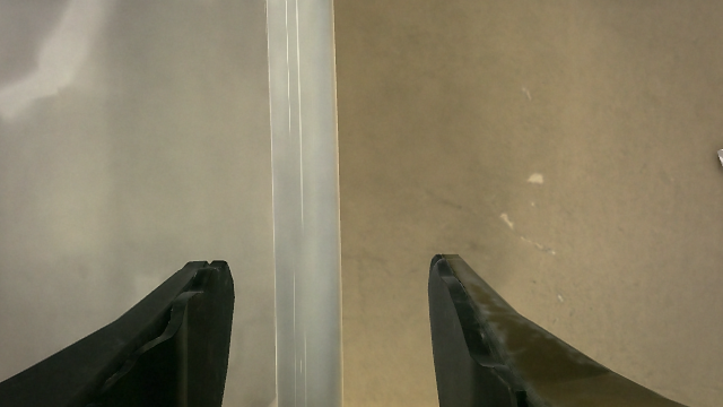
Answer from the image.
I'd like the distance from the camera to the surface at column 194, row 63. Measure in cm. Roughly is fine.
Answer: 33
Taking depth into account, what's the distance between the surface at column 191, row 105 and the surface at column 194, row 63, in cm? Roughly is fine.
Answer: 2
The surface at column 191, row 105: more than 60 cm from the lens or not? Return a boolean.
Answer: false
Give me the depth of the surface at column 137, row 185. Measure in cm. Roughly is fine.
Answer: 33
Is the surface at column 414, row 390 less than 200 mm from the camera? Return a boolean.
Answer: false
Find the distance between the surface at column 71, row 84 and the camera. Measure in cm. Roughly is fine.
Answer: 33
